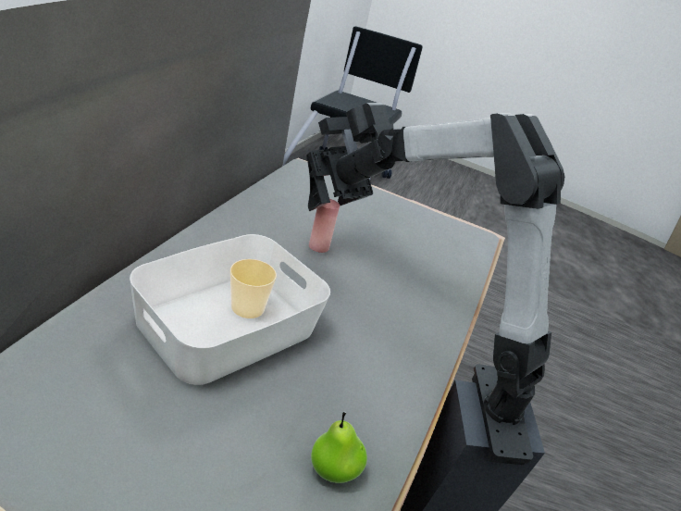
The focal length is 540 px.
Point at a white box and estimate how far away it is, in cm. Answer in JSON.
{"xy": [167, 287], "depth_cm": 89.0}
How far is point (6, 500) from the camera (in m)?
0.548
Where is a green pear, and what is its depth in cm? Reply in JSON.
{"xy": [328, 454], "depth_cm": 64.0}
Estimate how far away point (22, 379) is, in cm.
70.6
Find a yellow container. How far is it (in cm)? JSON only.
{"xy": [248, 291], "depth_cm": 86.4}
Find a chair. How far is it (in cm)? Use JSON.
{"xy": [295, 143], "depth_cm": 288.6}
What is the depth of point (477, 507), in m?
0.853
